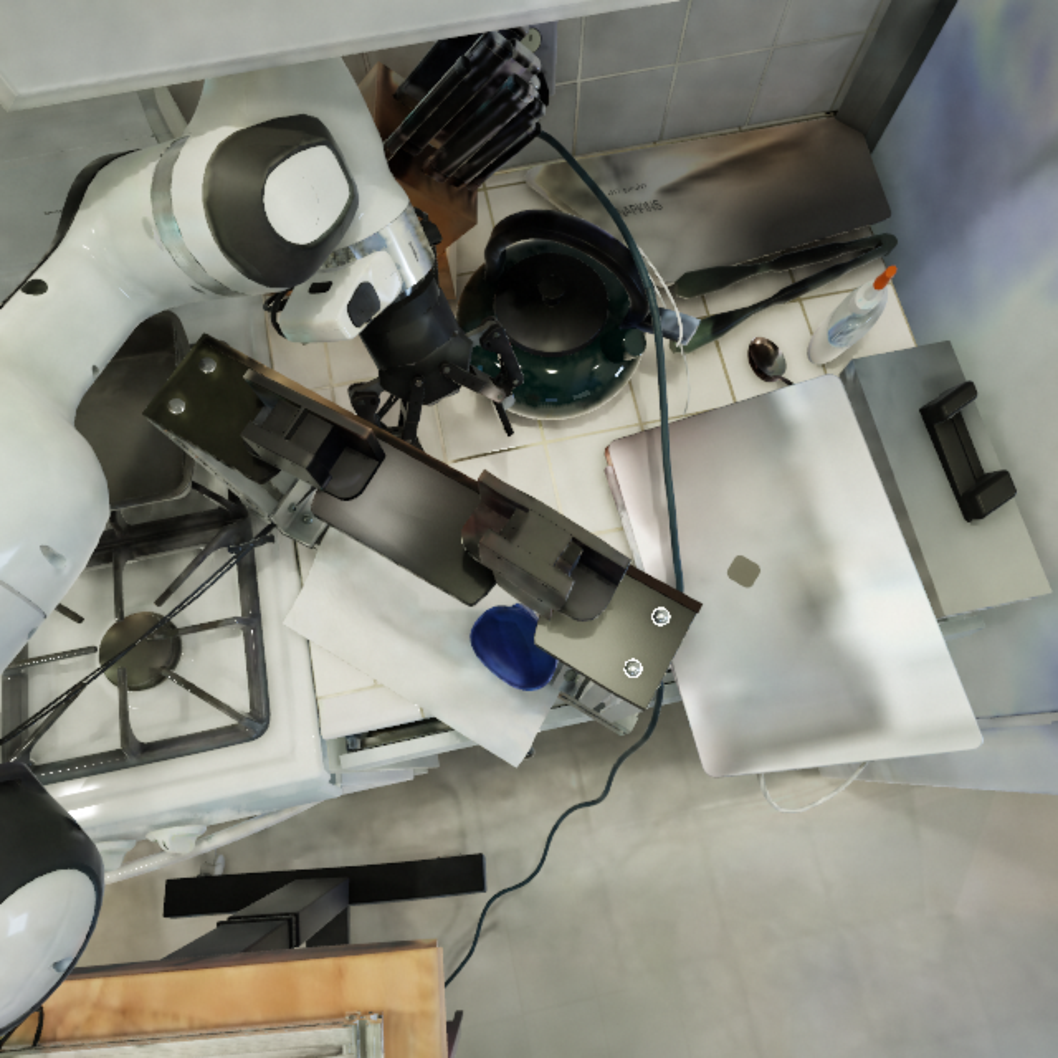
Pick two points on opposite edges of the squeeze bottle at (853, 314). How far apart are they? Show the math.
Actual size ≈ 4.2 cm
Edge pixels: (841, 302), (869, 330)
Size in pixels = √((869 - 841)² + (330 - 302)²) = 40 px
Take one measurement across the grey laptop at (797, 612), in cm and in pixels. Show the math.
Actual size ≈ 35.5 cm
Edge pixels: (730, 403), (846, 763)
Size in pixels = √((846 - 730)² + (763 - 403)²) = 378 px
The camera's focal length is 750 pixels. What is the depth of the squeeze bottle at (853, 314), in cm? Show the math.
Depth = focal length × actual size / size in pixels = 750 × 4.2 / 40 = 78.8 cm
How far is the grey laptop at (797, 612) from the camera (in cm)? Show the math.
Depth = focal length × actual size / size in pixels = 750 × 35.5 / 378 = 70.4 cm
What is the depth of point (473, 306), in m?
0.780
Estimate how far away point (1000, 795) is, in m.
1.593
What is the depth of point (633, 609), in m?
0.505
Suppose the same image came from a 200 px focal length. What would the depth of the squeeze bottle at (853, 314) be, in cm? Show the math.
Depth = focal length × actual size / size in pixels = 200 × 4.2 / 40 = 21.0 cm
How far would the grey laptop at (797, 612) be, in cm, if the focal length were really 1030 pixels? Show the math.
Depth = focal length × actual size / size in pixels = 1030 × 35.5 / 378 = 96.7 cm
